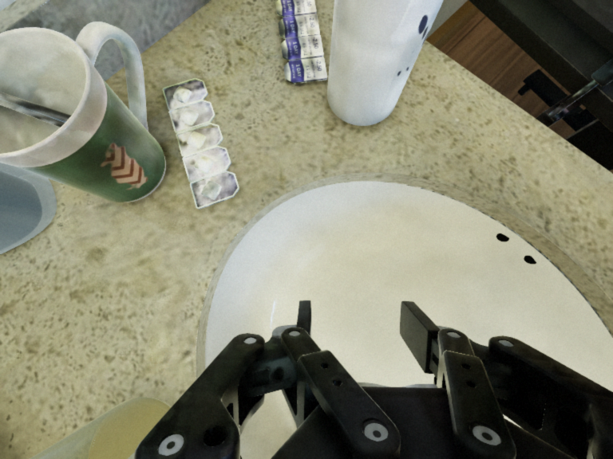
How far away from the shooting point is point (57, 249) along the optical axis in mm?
250

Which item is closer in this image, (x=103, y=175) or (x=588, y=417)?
(x=588, y=417)

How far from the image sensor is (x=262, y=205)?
0.26 meters

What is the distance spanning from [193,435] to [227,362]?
0.098 ft

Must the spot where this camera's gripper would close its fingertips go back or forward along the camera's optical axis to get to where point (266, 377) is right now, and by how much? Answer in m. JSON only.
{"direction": "back", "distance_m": 0.057}

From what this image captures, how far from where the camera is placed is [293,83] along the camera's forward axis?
27.8cm

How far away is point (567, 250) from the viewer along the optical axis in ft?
0.79

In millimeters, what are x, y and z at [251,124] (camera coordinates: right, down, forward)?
(-57, -108, 275)

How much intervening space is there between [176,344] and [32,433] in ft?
0.43

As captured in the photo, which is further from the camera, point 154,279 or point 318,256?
point 318,256

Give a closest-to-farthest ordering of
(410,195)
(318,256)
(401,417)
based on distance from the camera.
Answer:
1. (401,417)
2. (410,195)
3. (318,256)

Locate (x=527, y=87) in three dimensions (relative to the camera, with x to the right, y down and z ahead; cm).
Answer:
(97.4, -62.6, 117.7)

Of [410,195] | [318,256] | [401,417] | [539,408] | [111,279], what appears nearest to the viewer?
[401,417]

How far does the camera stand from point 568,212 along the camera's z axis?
24.8cm

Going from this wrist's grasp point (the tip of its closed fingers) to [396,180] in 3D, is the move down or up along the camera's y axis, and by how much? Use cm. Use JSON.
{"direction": "up", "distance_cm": 10.2}

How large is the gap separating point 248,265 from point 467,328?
29.5 centimetres

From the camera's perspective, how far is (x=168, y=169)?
0.872 ft

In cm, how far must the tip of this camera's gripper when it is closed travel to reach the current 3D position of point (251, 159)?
17.9

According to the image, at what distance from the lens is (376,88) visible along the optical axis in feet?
0.72

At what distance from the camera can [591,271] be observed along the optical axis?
0.24m

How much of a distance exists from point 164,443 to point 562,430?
12.4 centimetres

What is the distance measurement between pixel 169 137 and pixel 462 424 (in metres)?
0.31

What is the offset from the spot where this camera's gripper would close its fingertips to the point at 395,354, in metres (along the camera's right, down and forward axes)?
(0.093, 0.120, 0.203)

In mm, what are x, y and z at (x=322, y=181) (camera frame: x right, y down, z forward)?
(16, -48, 266)

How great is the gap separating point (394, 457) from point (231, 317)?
0.26 m

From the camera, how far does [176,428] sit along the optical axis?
0.225 feet

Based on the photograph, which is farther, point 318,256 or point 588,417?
point 318,256
